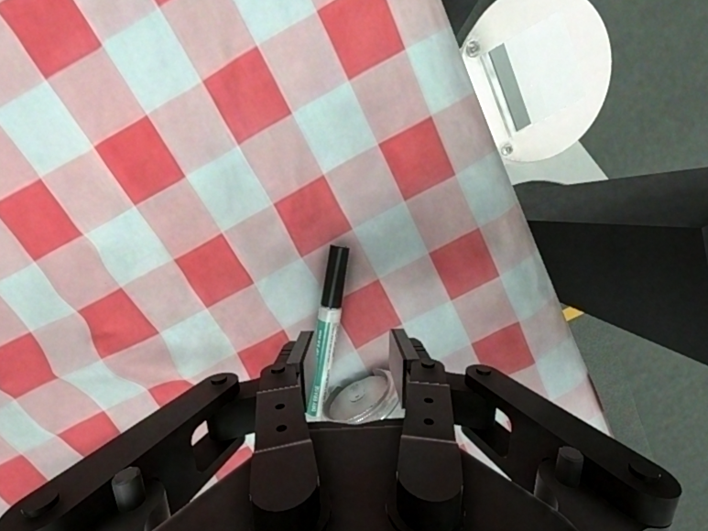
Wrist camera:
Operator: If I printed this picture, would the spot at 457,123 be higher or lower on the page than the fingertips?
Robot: In the picture, the spot at 457,123 appears higher than the fingertips.
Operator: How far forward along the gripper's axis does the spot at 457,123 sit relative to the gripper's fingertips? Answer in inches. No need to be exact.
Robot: Approximately 3 inches.
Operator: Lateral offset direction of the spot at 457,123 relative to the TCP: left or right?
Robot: Easy: right.
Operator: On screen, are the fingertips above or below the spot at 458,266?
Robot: In the picture, the fingertips are below the spot at 458,266.
